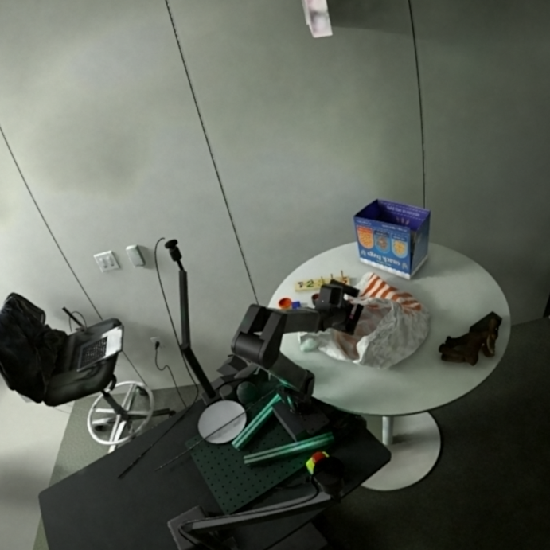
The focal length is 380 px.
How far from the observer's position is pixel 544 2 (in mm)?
1182

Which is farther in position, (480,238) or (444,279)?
(480,238)

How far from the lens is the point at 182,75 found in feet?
4.798

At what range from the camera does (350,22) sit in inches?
52.89

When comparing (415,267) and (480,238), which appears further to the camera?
(480,238)

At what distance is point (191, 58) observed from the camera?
1.421m

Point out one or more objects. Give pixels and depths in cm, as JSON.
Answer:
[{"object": "wheeled seat", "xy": [28, 343], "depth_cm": 180.4}, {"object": "white saucer", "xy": [208, 422], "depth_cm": 119.0}, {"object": "laptop", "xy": [109, 347], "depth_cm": 192.1}]

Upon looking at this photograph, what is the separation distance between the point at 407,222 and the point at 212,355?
1.546m

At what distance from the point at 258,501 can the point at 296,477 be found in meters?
0.131

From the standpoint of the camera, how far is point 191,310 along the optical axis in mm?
2228

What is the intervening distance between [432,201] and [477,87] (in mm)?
638

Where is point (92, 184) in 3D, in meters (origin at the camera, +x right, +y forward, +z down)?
(-0.902, 1.732, -0.461)

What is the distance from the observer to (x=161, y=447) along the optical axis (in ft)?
3.792

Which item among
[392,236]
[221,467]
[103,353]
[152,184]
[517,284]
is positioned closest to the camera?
[221,467]

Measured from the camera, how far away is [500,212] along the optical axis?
1876mm

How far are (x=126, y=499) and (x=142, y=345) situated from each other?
1.462 metres

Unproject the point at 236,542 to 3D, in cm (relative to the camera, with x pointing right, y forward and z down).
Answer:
(-10.7, 85.6, 71.7)

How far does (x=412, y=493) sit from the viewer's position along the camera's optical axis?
169.5 cm
